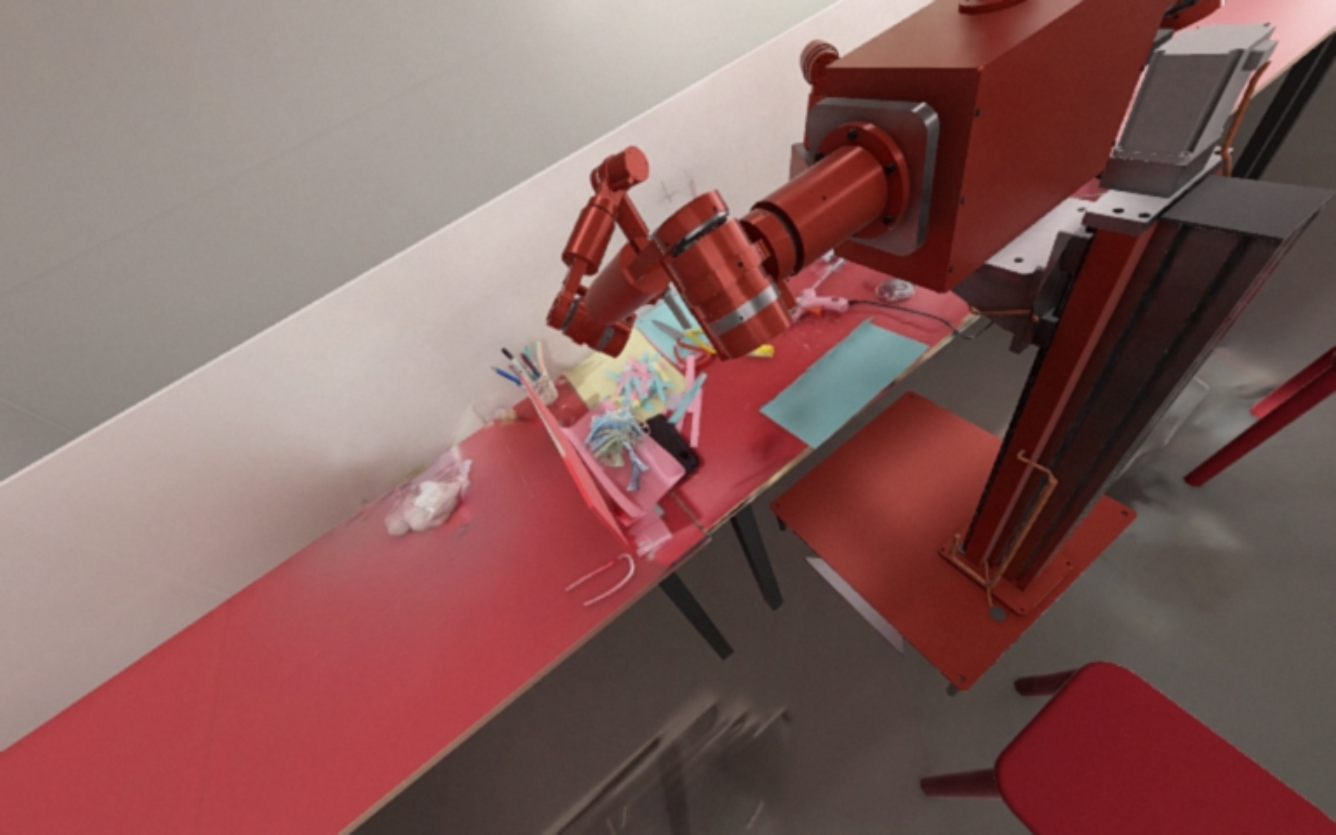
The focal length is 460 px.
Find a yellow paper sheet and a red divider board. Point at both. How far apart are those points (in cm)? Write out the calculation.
Yellow paper sheet: at (602, 385), depth ≈ 105.7 cm
Red divider board: at (567, 461), depth ≈ 73.2 cm
Gap across the image ≈ 14.6 cm
Depth gap = 105.7 - 73.2 = 32.5 cm
Distance = √(gap across the image² + depth gap²) = √(14.6² + 32.5²) = 35.6 cm
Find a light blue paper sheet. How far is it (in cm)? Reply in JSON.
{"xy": [867, 348], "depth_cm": 88.4}
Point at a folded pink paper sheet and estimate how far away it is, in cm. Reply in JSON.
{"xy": [658, 467], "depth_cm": 84.1}
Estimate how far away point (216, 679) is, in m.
0.852
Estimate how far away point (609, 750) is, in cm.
124.6
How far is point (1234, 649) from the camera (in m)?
1.009
